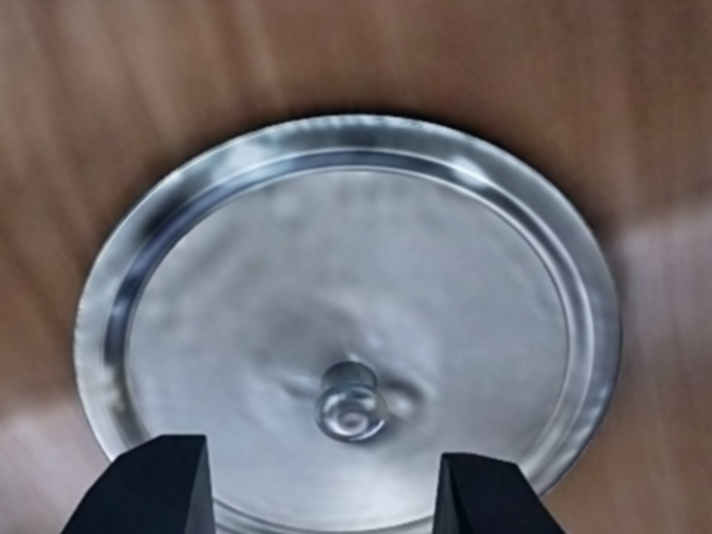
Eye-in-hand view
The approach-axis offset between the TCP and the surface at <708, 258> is 1.5 inches.
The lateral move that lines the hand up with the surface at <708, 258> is 2.7 inches to the right.
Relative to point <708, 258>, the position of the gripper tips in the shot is lower.
